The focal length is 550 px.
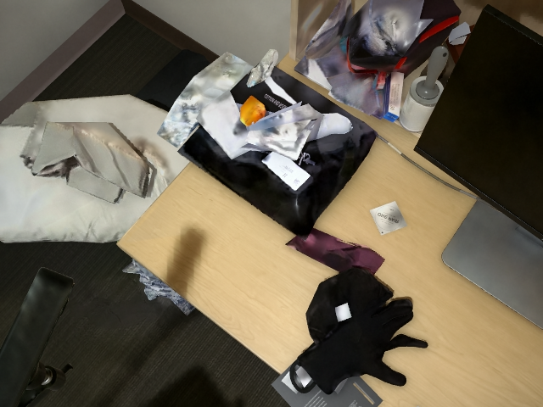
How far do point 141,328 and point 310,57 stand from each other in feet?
3.52

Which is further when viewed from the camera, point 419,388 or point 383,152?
point 383,152

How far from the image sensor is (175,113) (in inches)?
47.00

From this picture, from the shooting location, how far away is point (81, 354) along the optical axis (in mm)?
1759

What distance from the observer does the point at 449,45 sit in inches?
44.79

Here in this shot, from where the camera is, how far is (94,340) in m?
1.77

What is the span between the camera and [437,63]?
97.8 cm

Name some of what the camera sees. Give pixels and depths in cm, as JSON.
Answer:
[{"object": "black glove", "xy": [355, 323], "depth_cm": 96.5}]

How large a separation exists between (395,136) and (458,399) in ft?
1.75

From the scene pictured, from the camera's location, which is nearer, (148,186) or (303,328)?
(303,328)

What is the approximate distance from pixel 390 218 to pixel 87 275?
116.9 cm

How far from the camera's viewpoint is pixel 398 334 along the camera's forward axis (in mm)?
1013

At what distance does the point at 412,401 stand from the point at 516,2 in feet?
2.51

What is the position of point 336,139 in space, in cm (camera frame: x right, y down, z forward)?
(13.4, -13.2, 113.1)

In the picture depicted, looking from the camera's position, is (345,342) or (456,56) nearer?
(345,342)

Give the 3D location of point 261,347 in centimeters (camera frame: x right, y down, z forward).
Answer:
(-1.8, 26.6, 101.1)

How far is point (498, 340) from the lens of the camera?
1.00 metres

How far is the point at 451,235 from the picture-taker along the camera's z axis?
1083mm
